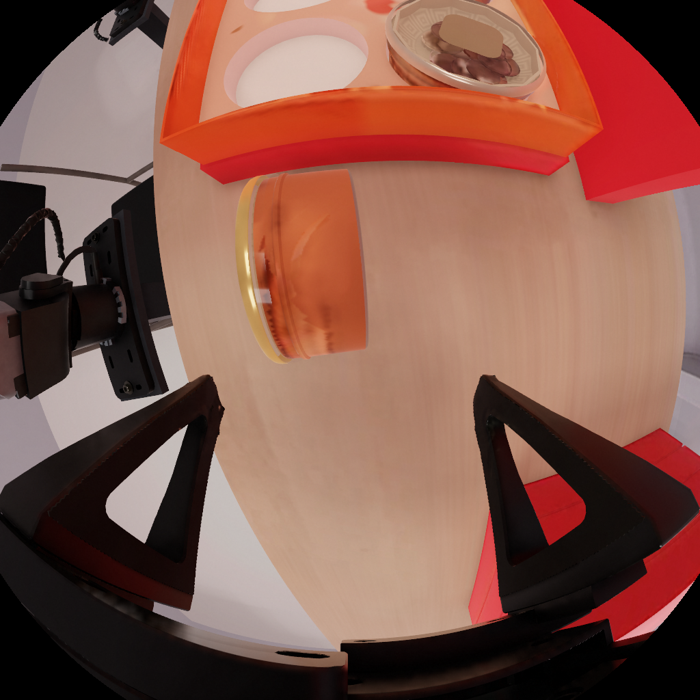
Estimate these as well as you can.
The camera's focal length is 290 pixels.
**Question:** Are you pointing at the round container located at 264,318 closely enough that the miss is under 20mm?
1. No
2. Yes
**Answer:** 1. No

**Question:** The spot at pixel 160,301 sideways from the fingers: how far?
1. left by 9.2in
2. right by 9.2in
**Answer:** 1. left by 9.2in

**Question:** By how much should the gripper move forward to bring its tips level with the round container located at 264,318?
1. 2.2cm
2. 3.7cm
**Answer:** 2. 3.7cm

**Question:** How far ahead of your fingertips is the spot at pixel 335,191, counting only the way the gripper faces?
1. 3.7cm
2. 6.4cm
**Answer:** 2. 6.4cm

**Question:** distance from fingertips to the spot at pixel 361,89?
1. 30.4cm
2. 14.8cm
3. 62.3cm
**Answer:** 2. 14.8cm

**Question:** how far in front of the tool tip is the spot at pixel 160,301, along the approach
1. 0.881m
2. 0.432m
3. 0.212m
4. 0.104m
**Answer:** 3. 0.212m

